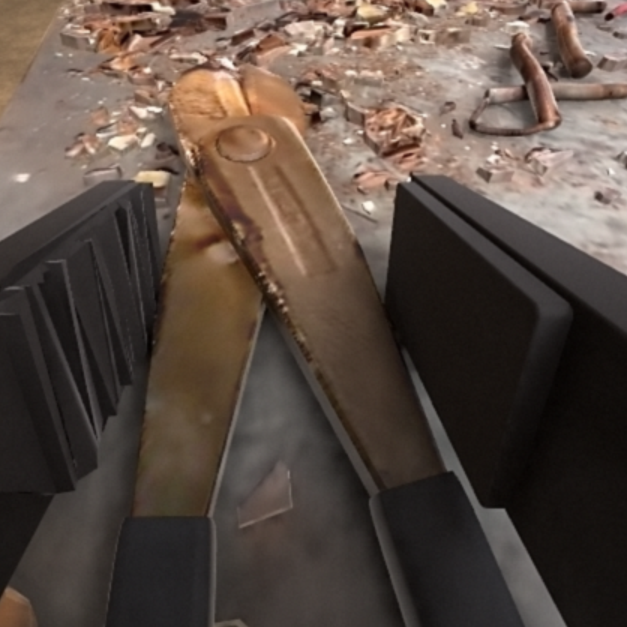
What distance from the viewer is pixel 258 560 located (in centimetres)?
6.8

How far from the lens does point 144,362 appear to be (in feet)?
0.26

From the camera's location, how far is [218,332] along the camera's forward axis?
75 millimetres

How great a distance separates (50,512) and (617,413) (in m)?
0.08

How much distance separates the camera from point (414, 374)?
0.279 feet

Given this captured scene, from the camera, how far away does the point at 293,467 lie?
0.07 m

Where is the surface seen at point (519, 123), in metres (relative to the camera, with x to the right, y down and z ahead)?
(0.065, -0.064, 0.132)

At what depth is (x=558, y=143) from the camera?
0.13 meters

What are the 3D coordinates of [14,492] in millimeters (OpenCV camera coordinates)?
(-32, 18, 42)

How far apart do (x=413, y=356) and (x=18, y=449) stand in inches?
2.27

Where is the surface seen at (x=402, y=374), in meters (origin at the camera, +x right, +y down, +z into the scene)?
(0.013, 0.008, 0.072)

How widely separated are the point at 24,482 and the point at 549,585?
5.4 cm

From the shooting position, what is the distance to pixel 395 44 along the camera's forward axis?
0.16 metres

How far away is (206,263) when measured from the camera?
8.3 cm

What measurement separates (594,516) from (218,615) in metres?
0.05

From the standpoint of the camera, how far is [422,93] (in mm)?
139

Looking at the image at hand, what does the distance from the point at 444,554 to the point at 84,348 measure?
0.05m
